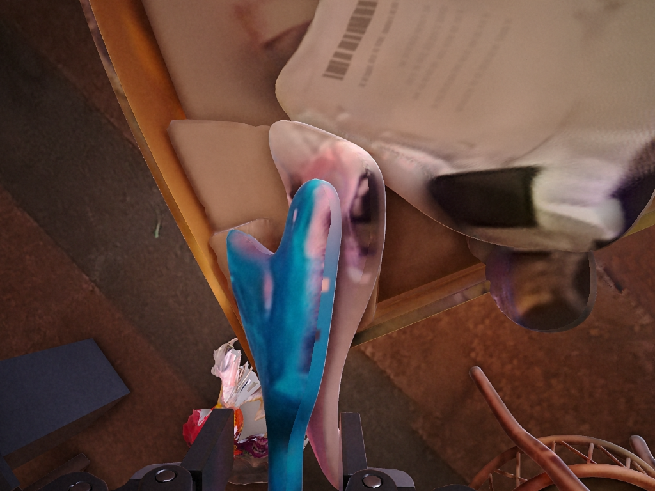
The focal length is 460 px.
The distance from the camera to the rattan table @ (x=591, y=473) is 21 in.
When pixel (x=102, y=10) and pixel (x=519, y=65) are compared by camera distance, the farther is pixel (x=102, y=10).
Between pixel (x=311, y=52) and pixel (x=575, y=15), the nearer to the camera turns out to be pixel (x=575, y=15).
